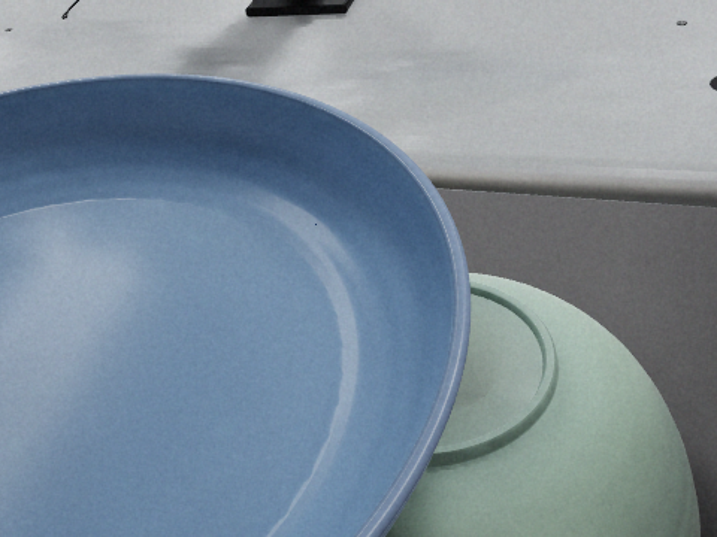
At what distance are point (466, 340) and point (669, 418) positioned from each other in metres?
0.096

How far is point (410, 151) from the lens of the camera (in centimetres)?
40.5

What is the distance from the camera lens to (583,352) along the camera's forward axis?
0.725 ft

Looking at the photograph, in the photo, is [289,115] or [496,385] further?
[289,115]

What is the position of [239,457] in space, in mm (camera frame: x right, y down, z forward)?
(-23, 37, 172)

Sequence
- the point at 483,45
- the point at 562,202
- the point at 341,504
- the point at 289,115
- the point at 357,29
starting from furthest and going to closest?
the point at 357,29, the point at 483,45, the point at 562,202, the point at 289,115, the point at 341,504

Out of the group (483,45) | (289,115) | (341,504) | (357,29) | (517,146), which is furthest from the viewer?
(357,29)

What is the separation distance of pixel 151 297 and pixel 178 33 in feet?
1.227

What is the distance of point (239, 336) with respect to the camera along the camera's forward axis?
0.198 metres

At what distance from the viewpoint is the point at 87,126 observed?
0.255 meters

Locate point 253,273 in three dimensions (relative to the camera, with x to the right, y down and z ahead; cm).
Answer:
(-2.5, 0.1, 21.5)

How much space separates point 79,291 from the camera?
0.711ft

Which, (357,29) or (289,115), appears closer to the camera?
(289,115)

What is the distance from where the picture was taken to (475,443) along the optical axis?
0.195 metres

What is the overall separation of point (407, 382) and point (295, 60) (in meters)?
0.353

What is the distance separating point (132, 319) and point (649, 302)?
0.602 feet

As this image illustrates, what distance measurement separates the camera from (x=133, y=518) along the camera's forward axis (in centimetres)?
16.4

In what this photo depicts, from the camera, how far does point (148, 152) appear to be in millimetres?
252

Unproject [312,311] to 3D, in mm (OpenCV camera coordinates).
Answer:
(-10, 10, 202)

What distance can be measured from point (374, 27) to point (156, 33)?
0.141m

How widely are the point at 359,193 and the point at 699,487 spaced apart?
0.411 ft

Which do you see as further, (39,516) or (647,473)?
(647,473)

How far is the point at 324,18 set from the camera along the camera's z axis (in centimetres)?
53.3
